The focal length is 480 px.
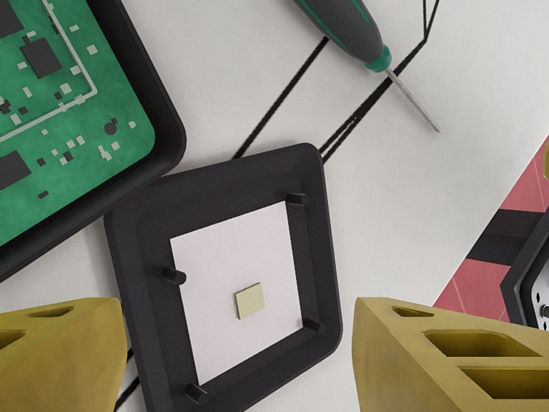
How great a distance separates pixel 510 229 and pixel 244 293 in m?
0.375

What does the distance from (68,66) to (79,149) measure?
0.026 m

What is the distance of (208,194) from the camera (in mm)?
197

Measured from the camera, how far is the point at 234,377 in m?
0.214

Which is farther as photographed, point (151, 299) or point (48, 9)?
point (151, 299)

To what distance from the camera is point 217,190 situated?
0.200 metres

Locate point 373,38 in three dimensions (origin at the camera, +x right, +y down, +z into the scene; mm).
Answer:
(48, -81, 233)

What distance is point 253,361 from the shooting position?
220 millimetres

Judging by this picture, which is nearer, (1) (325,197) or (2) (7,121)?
(2) (7,121)

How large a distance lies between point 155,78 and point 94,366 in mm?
110

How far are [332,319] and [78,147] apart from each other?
151mm

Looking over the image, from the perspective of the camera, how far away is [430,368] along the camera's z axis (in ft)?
0.172

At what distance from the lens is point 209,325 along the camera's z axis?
20.1 centimetres

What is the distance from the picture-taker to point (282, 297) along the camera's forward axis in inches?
8.94

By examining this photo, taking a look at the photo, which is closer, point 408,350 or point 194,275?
point 408,350

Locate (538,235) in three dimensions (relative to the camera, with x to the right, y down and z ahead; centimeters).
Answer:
(23.9, 2.7, 43.8)

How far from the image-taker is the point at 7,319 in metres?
0.071
